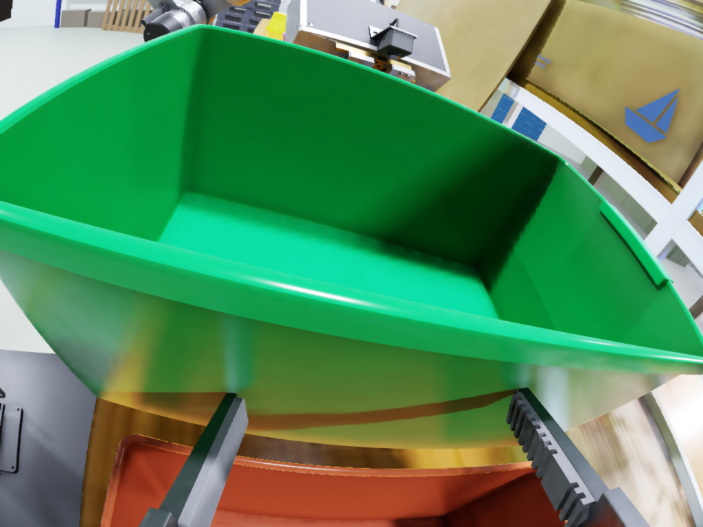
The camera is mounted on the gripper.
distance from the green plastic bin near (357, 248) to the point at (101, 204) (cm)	20.3
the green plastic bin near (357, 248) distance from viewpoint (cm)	30.1
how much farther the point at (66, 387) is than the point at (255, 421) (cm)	52.2
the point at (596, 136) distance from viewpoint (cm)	37.8
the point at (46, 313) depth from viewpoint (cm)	8.0
